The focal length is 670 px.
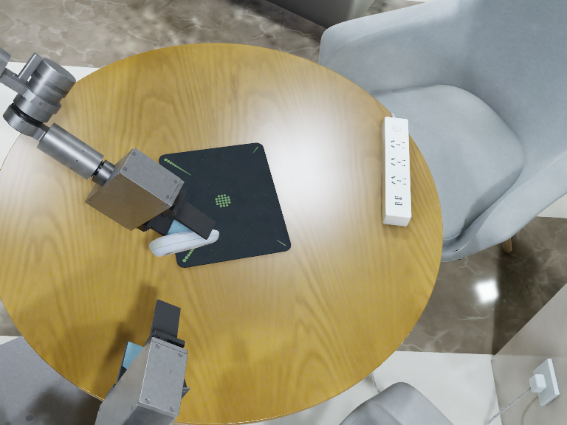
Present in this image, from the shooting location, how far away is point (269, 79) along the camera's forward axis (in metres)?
1.425

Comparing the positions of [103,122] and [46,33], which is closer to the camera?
[103,122]

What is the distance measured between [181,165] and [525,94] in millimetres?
1015

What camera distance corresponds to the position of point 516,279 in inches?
82.26

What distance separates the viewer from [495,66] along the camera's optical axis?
183.5 cm

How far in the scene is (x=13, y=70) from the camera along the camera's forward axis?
237.4 centimetres

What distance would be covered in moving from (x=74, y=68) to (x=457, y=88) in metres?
1.347

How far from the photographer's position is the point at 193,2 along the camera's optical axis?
8.709 ft

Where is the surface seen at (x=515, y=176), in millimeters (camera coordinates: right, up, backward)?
(596, 92, -1732)

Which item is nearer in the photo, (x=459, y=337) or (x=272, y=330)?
(x=272, y=330)

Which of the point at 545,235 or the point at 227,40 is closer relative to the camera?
the point at 545,235

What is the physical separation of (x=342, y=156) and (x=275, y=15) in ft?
4.910

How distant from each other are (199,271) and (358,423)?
17.91 inches

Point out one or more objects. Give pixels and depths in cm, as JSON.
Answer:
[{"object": "white power strip", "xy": [395, 138], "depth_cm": 132.3}, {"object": "white computer mouse", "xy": [174, 239], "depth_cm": 95.3}]

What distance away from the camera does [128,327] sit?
3.581 ft

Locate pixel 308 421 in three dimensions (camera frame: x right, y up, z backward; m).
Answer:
(0.068, -0.555, -1.788)

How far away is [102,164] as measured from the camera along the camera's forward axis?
3.146 ft

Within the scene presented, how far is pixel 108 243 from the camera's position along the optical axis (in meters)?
1.174
